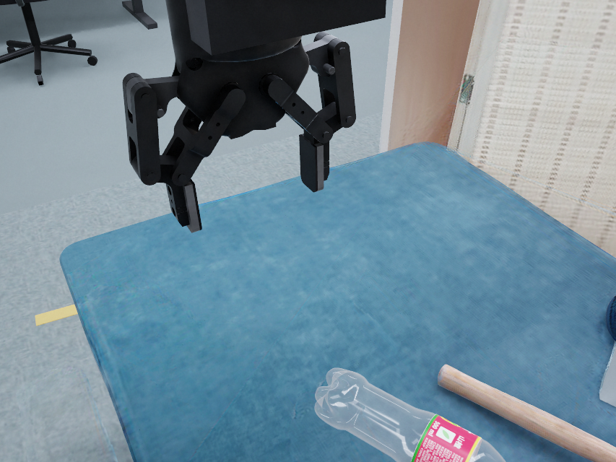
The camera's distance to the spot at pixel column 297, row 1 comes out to 9.8 inches.
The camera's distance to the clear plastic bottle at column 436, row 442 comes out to 21.2 inches.
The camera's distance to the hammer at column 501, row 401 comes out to 23.9 inches.
